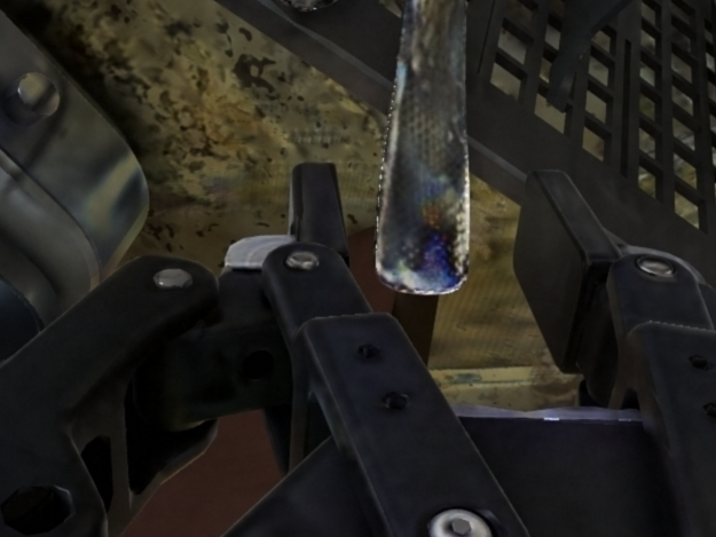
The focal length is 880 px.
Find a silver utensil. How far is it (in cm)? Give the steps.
Pixel: (421, 195)
Endpoints: (386, 124), (466, 126)
Span in the image = sqrt((466 - 386)^2 + (126 - 124)^2) = 80 px
True span ≈ 1.6 cm
Distance from the camera = focal length * true span / span in the image = 880 * 1.6 / 80 = 17.6 cm
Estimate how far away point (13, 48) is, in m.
0.326
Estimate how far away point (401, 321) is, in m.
0.349
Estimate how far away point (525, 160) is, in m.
0.182
